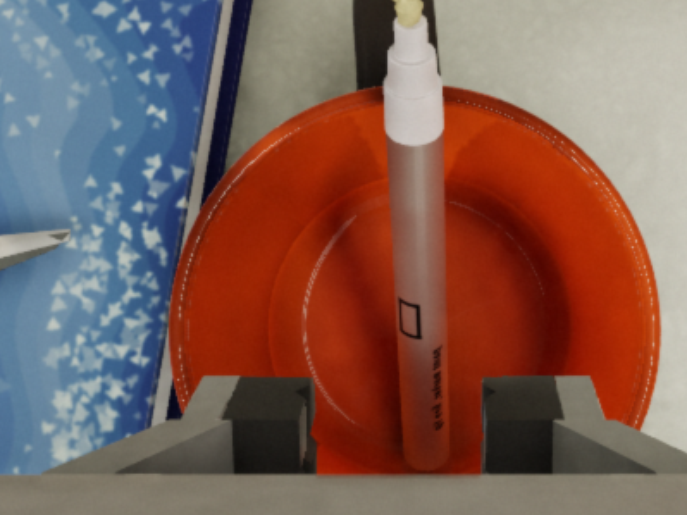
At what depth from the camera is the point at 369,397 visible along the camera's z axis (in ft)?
0.96

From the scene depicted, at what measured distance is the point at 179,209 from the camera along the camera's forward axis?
281 mm

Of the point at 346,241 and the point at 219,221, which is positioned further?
the point at 346,241

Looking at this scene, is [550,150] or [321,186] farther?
[321,186]

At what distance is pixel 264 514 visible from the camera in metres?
0.10

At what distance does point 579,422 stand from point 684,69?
7.01 inches

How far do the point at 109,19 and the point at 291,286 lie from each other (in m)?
0.08

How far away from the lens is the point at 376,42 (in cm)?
23.7

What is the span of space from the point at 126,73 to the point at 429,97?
105mm

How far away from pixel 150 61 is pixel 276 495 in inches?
7.59

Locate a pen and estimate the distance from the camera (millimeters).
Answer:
(419,154), 211 millimeters

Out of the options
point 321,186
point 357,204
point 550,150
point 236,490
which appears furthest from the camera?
point 357,204

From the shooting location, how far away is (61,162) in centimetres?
28.4

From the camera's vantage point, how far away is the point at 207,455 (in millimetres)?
144

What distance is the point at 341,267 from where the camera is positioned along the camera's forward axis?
0.963 ft

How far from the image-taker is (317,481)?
0.365ft

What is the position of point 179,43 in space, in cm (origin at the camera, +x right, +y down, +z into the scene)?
(-3.8, -5.0, 28.3)

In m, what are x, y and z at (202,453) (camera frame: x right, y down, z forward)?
(-0.016, 0.023, 0.143)
